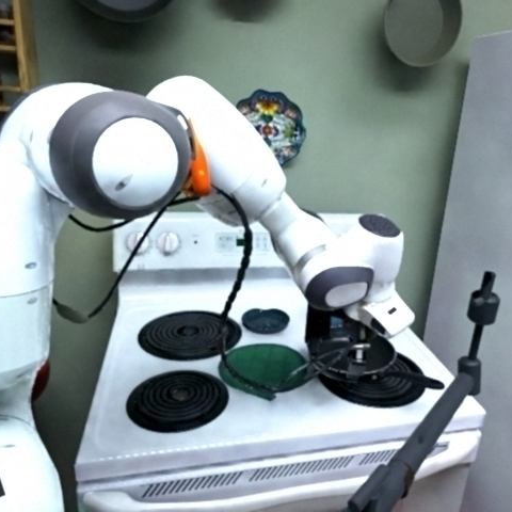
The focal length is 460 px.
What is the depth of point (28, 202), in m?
0.370
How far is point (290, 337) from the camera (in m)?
1.149
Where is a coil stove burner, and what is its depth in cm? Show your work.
Position in the image: (377, 385)
Edge pixels: (339, 386), (409, 386)
Apparent size = 409 − 339 = 70 px
Real size ≈ 15.1 cm
Depth = focal length × real size ÷ apparent size = 460 × 15.1 ÷ 70 = 99.2 cm
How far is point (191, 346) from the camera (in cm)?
106.0
